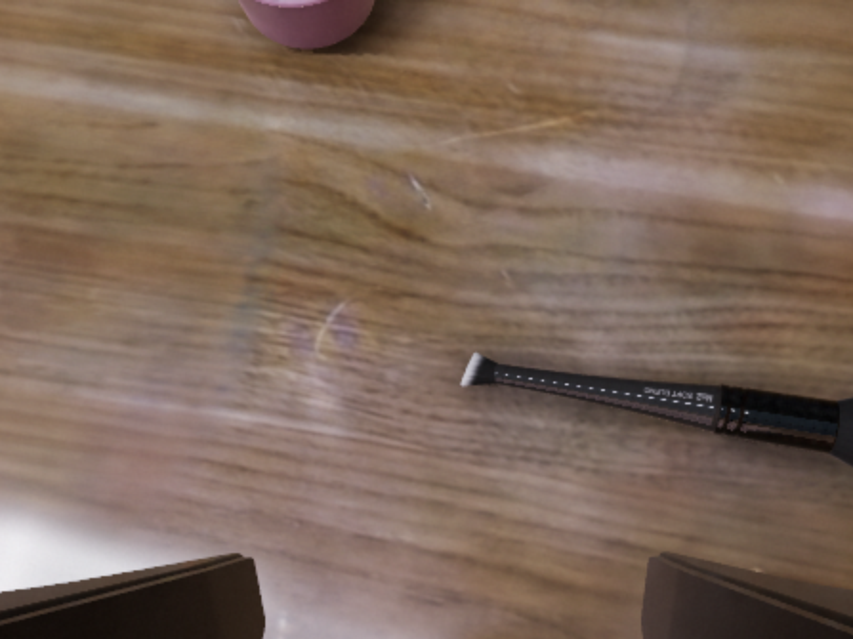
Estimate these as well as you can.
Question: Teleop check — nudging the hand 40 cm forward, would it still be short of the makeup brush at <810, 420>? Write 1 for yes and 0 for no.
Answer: 0

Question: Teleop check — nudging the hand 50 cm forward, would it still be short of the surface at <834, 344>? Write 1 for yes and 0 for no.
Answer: 0

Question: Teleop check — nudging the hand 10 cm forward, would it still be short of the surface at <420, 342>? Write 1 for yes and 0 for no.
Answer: 1

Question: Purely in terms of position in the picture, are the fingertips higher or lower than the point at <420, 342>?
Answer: lower

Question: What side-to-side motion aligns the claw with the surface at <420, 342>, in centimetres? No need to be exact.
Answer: left by 2

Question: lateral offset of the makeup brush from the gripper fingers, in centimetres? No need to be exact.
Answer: right by 11

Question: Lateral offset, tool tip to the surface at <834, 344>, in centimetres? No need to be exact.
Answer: right by 12

